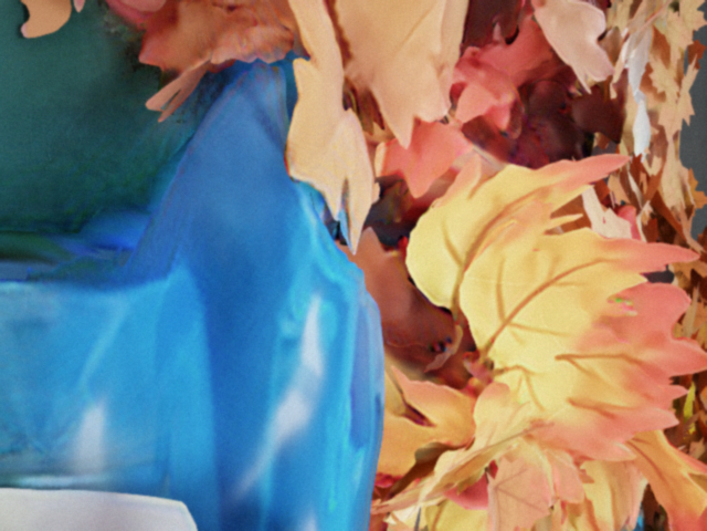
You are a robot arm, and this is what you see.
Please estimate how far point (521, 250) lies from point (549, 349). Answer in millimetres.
~54 mm
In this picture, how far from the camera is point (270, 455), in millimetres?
~219 mm
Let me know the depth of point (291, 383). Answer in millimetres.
~224 mm
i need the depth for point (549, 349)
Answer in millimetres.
~378 mm
